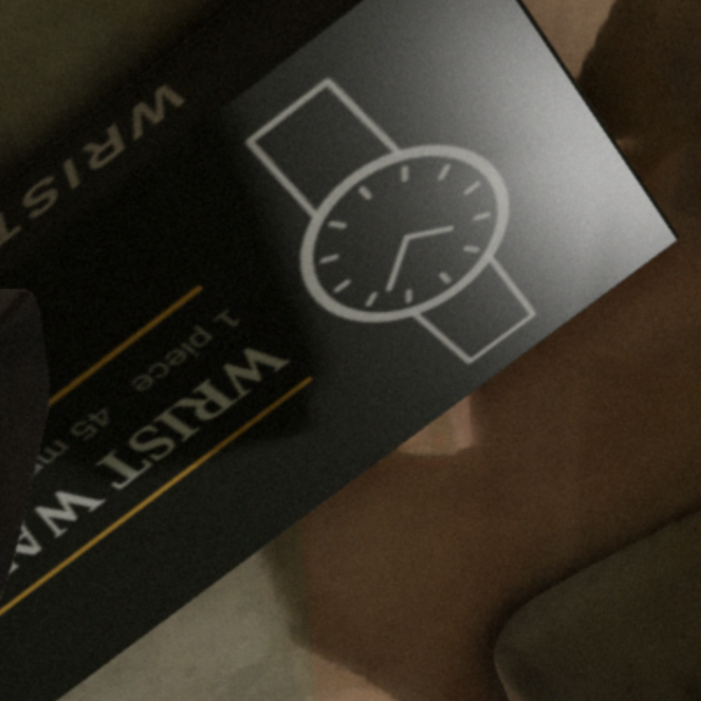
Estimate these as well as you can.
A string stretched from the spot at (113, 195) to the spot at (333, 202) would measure four centimetres.
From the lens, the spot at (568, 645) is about thirty-six centimetres away.
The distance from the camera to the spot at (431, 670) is thirty-eight centimetres.
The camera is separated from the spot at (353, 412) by twenty-eight centimetres.
